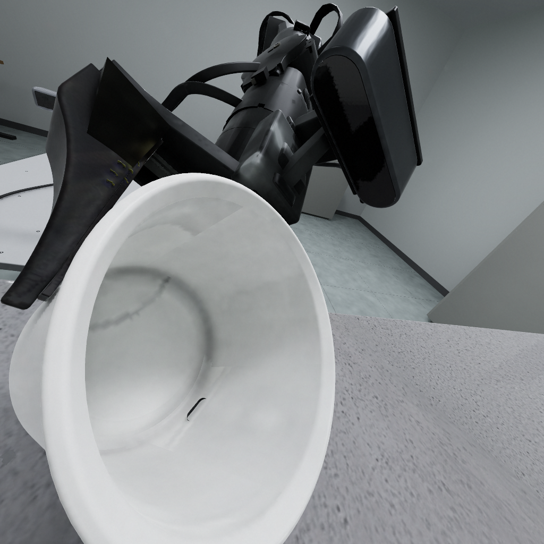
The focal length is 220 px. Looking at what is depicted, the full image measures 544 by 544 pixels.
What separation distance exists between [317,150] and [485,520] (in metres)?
0.325

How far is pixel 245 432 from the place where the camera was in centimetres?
8.6

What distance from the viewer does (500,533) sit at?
7.05 inches

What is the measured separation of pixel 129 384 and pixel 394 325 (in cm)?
38.8

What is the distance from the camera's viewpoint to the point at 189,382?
0.406ft

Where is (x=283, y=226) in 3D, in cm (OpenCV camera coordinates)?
(0.5, -1.9, 9.1)

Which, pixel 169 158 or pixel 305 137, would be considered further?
pixel 305 137

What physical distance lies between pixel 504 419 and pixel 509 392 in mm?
71

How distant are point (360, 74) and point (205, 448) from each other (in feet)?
0.496

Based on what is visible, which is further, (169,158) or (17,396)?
(169,158)

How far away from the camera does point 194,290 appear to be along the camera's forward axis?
0.137m

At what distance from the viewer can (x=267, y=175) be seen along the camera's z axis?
100mm

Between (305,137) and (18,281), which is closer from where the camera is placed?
(18,281)

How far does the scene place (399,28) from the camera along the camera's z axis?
0.080 meters

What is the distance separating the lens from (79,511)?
0.084 ft

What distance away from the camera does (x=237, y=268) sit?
114 mm

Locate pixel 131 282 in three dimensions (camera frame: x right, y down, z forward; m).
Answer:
(-0.074, 0.005, 0.113)

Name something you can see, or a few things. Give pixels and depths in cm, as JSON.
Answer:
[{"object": "white cup", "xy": [201, 446], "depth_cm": 8.6}]
